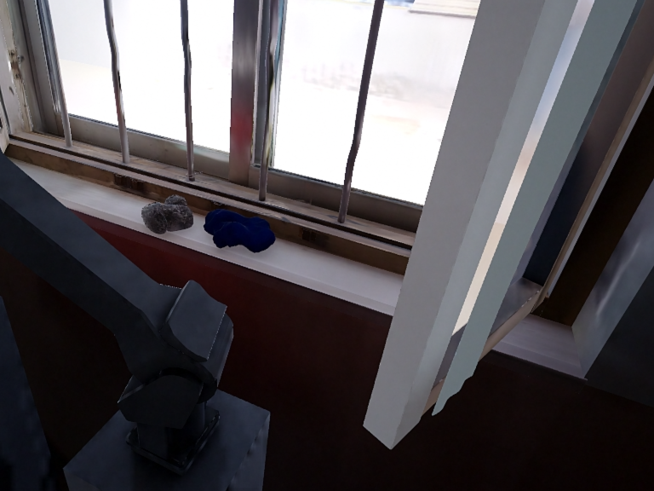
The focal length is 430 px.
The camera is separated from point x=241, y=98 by 80.2 cm.
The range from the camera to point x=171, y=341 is 30.0 cm.
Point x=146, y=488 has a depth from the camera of 36.0 cm.
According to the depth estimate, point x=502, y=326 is 51.2 cm from the camera.
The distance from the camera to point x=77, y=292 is 29.6 cm.
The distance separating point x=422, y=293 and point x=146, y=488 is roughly 29.2 cm.
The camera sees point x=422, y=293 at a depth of 31.1 cm.
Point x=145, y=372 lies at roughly 31.3 cm from the camera.
